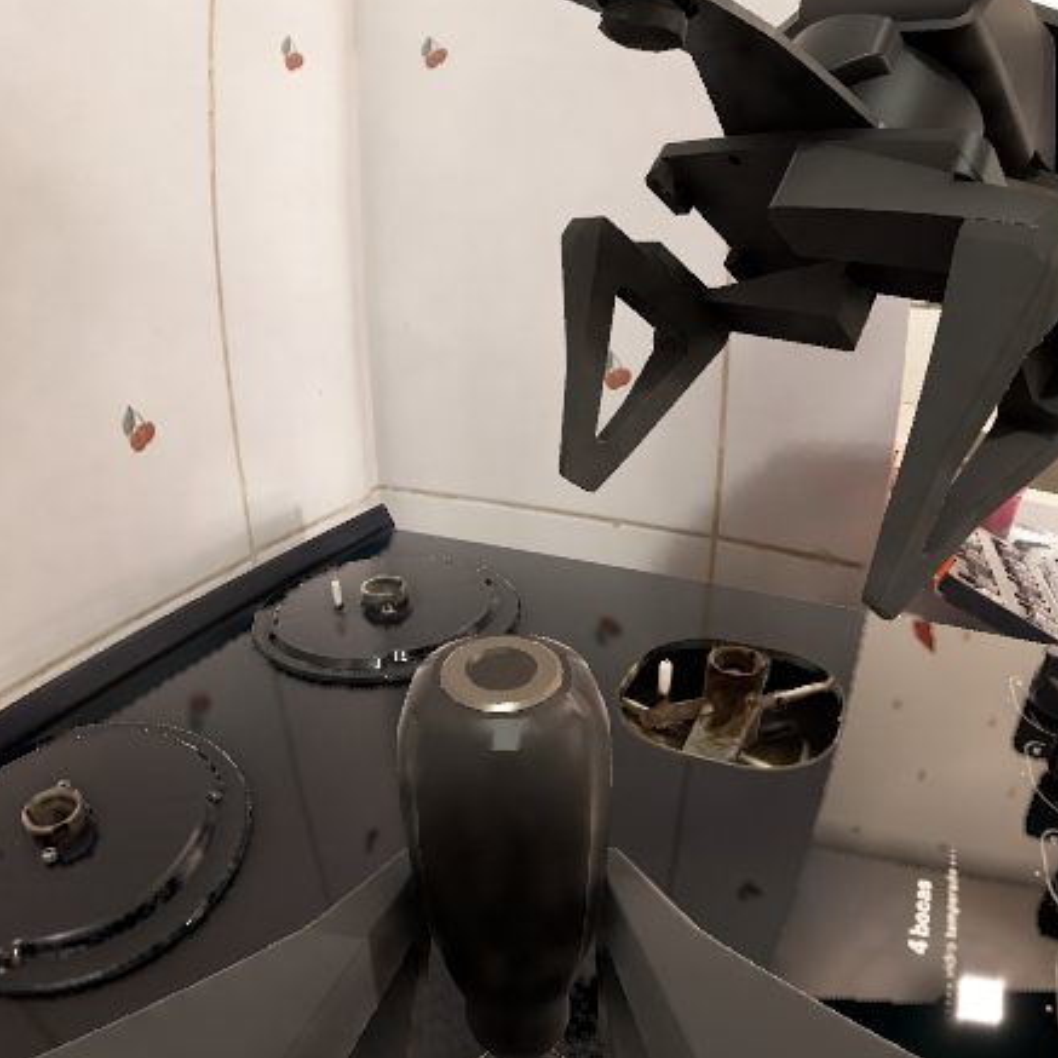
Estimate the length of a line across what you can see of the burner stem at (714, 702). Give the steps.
Actual span ≈ 4.4 cm
Opposite edges: (708, 733), (725, 646)
Apparent span = √((725 - 708)² + (733 - 646)²) = 89 px
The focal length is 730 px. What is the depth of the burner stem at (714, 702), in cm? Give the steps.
Depth = focal length · actual span / apparent span = 730 · 4.4 / 89 = 36.1 cm
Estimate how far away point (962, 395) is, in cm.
11.3
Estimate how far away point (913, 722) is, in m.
0.320
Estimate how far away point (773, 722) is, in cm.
43.7
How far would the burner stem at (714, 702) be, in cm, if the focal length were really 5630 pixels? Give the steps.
Depth = focal length · actual span / apparent span = 5630 · 4.4 / 89 = 278.3 cm
